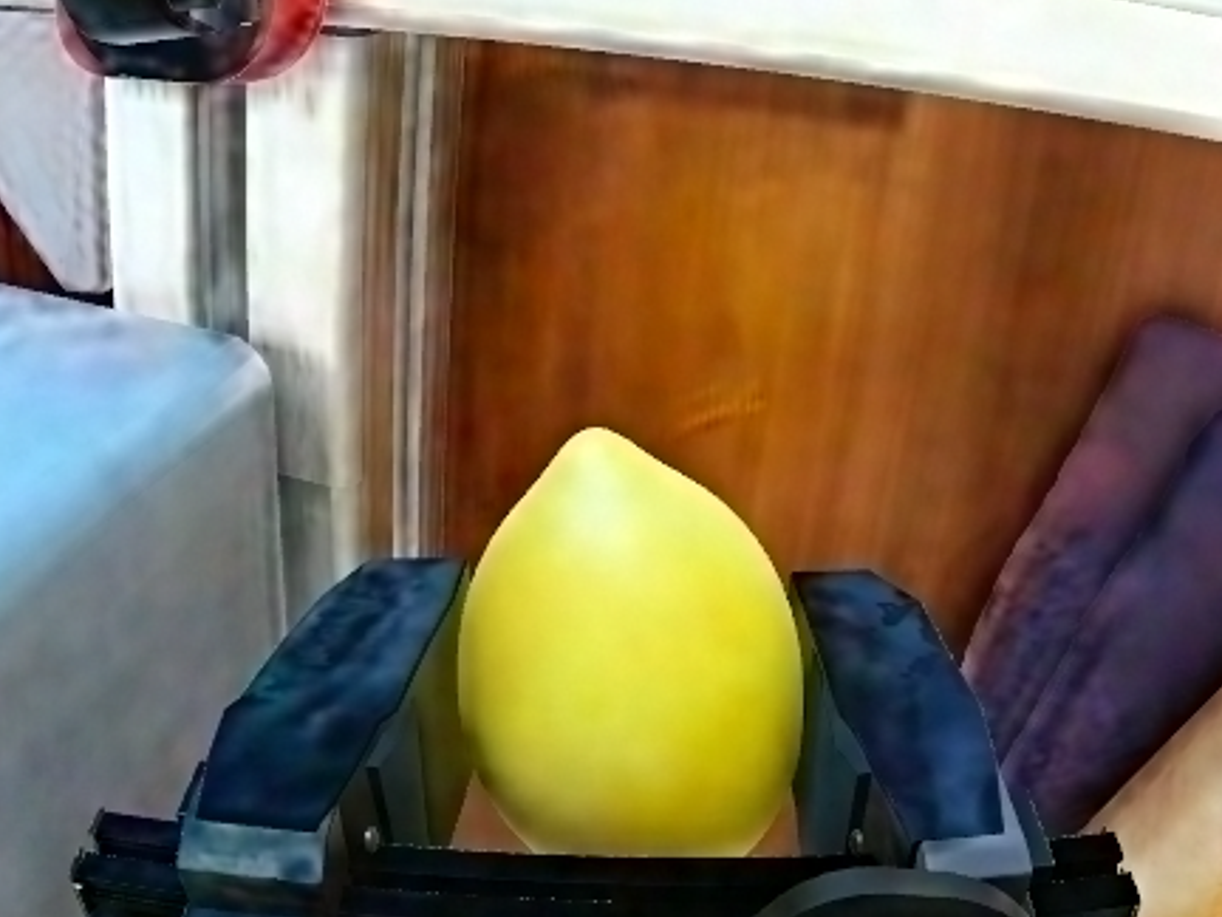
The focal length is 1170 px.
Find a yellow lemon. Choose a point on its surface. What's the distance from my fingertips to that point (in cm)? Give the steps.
Where the fingertips would meet: pixel (633, 639), depth ≈ 14.0 cm
Yellow lemon: pixel (623, 649), depth ≈ 11.3 cm
Ahead = object depth − fingertip depth = 11.3 − 14.0 = -2.7 cm
Right of the fingertips ≈ -0.1 cm
Down from the fingertips ≈ -0.7 cm
Total distance = √(ahead² + right² + down²) = √((-2.7)² + (-0.1)² + (-0.7)²) = 2.8 cm
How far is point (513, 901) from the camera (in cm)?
9.5
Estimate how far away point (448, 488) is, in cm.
19.5
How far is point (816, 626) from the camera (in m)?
0.123
